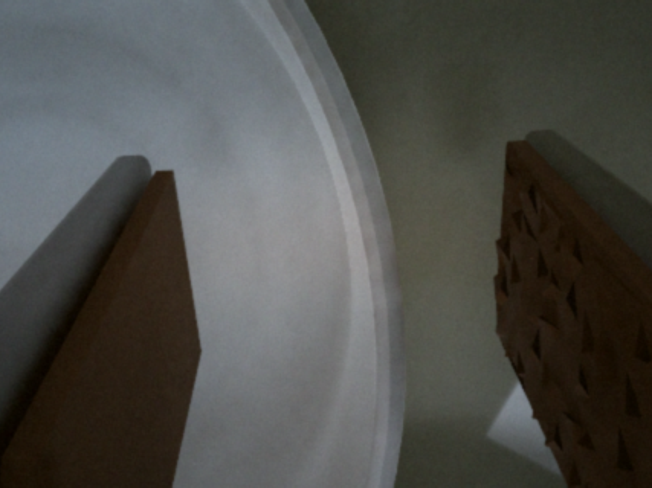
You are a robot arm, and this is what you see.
Q1. Is it more than 340 millimetres from the camera to the surface at [449, 417]? Answer in JSON.
A1. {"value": false}

Q2. How far away does the surface at [333, 208] sit from the point where this was shot (millimeters)? Answer in JSON.
A2. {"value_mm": 116}

Q3. Which has the lower depth value, the surface at [138, 232] or the surface at [413, 407]? Answer in JSON.
A3. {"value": "surface at [138, 232]"}

Q4. ok so the surface at [174, 267] and the surface at [348, 316], which one is further away from the camera in this shot
Answer in JSON.
A4. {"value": "surface at [348, 316]"}

Q5. Distance between the surface at [138, 232] and the surface at [348, 316] please
Report lengths in millimeters. Answer in JSON.
A5. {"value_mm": 53}

Q6. Tell me the distance from the camera to the surface at [399, 369]. Report lengths in millimeters. Answer in JSON.
A6. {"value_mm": 72}

Q7. What's the as-the-crow-flies distance from the surface at [333, 208] to the surface at [399, 369] (millimeters)? Answer in JSON.
A7. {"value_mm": 48}

